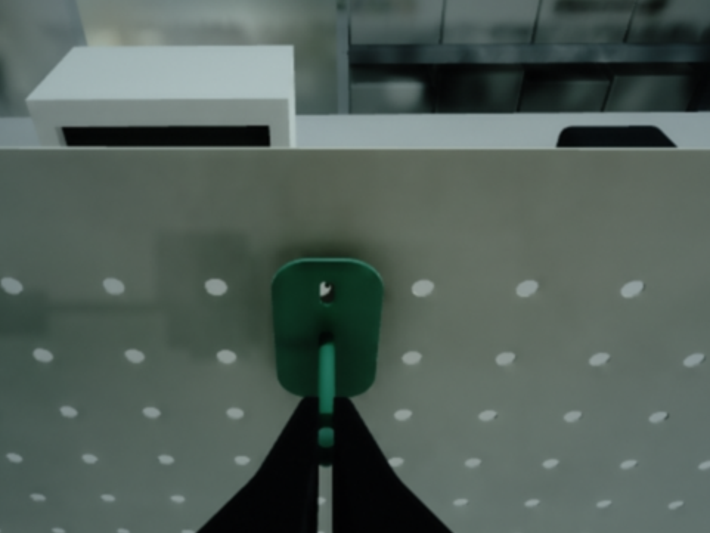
- Check the photo: how much farther is pixel (x=321, y=511) than pixel (x=357, y=347) (cm)?
- 8.0 centimeters.
- Tell me how far into the scene pixel (x=93, y=335) sits, measured from the camera. I need it in cm.
- 15.4 centimeters.
- How long would a straight line from pixel (x=331, y=170) to the green hook at (x=325, y=358) be (cm)?
- 4.0 centimeters.
- What distance is there between pixel (x=374, y=405) and pixel (x=678, y=285) (cm)?
- 8.7 centimeters.
- What's the distance to the green hook at (x=325, y=358) from the camera position (cm)?
- 12.6 centimeters.
- Let me check the distance from pixel (x=357, y=347) to pixel (x=321, y=511). I need it in cm.
- 10.9 centimeters.
